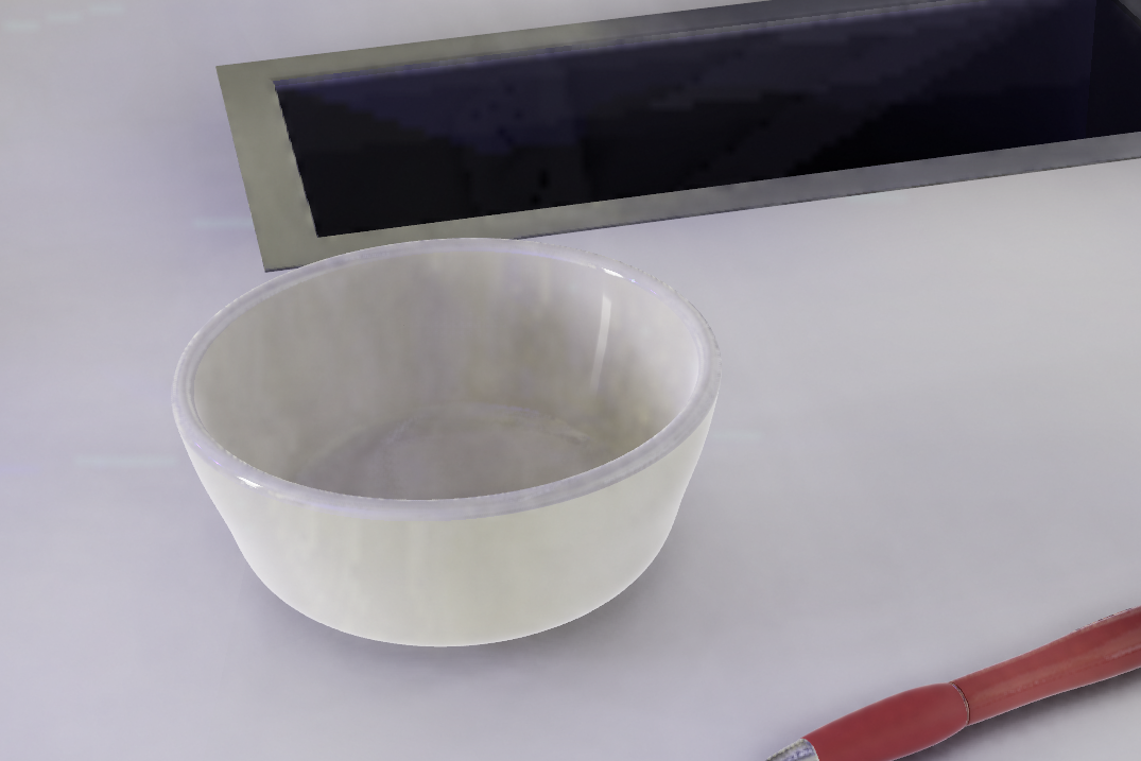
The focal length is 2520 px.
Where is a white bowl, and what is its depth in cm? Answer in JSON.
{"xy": [341, 468], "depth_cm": 64.5}
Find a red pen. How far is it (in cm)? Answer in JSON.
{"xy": [935, 714], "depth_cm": 55.5}
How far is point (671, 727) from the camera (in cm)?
57.4
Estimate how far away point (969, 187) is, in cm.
80.0
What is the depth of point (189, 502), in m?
0.663
